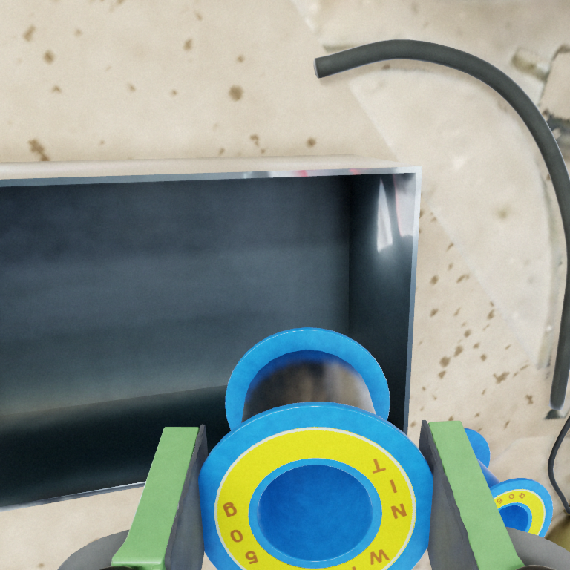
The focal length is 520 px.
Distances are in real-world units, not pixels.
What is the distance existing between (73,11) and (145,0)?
23mm

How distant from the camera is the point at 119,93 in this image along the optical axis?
17.9cm

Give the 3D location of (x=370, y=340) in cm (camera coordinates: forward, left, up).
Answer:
(20.7, -3.4, -2.2)

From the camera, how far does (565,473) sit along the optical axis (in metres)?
0.301

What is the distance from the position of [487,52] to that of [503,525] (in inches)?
7.50

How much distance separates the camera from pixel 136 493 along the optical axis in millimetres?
228

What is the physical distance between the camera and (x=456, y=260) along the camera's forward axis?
237 millimetres

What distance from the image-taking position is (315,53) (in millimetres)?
193

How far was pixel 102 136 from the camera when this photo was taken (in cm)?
18.2

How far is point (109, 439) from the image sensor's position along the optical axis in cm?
18.5

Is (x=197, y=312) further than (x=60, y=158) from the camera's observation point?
Yes

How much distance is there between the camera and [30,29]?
167 millimetres

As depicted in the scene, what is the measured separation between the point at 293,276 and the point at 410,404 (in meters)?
0.095

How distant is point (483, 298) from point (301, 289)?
0.307 feet

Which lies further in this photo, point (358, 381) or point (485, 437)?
point (485, 437)

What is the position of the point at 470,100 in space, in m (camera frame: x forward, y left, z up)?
(0.216, -0.077, 0.077)

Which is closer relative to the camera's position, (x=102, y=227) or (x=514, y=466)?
(x=102, y=227)

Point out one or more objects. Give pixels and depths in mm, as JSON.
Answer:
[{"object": "blue solder spool", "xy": [304, 421], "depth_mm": 99}]
